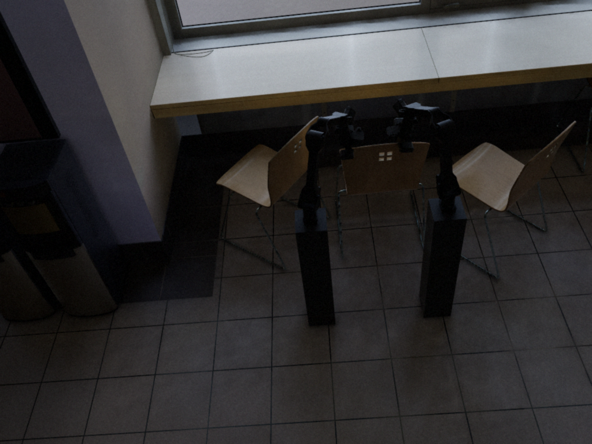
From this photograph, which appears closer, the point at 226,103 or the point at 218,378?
the point at 218,378

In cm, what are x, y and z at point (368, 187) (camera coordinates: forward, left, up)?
(297.5, -37.8, 17.9)

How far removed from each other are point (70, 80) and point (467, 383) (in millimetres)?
2300

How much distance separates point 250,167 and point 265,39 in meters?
0.978

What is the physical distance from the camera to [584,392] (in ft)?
8.609

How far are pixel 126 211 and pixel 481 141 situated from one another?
2.385 meters

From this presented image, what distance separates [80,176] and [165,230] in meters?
0.659

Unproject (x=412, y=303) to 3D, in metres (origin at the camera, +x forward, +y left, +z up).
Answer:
(3.057, -0.624, -0.435)

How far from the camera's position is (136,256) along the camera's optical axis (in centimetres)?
339.1

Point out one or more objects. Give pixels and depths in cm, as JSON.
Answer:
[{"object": "wooden chair", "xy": [371, 168], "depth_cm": 283.5}]

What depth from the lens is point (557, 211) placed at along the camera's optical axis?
340.6 centimetres

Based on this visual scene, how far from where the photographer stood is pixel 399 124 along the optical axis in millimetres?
2593

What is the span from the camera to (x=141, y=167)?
10.062ft

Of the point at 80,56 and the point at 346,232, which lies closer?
the point at 80,56

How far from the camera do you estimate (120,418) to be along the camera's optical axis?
2765mm

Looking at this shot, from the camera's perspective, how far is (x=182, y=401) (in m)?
2.794

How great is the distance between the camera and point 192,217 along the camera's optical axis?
3.677 meters
